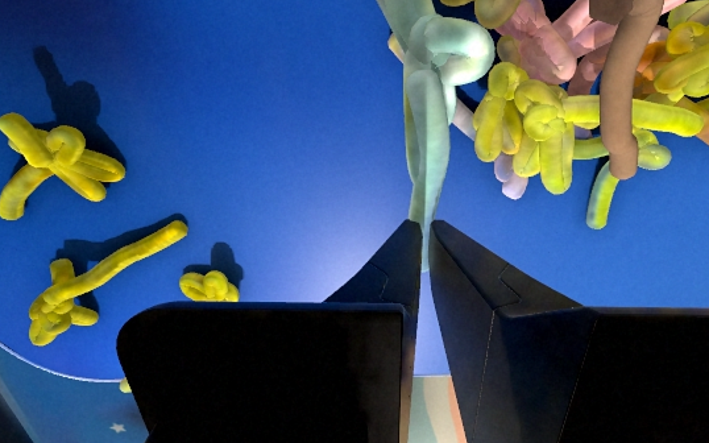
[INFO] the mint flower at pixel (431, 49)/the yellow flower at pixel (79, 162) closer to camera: mint flower
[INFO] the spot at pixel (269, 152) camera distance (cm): 15.3
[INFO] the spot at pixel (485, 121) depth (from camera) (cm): 11.5
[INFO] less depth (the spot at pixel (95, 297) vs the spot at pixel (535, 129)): spot at pixel (535, 129)
